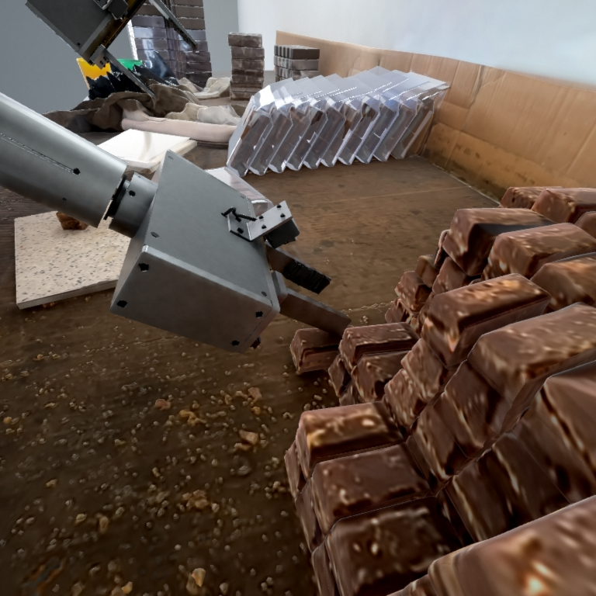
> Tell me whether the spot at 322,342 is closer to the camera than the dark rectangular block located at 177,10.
yes
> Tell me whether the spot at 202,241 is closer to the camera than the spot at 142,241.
no
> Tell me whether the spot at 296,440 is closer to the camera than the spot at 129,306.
no
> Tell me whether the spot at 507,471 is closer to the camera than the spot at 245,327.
yes
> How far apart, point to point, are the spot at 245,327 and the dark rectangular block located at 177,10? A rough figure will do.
about 1.43m
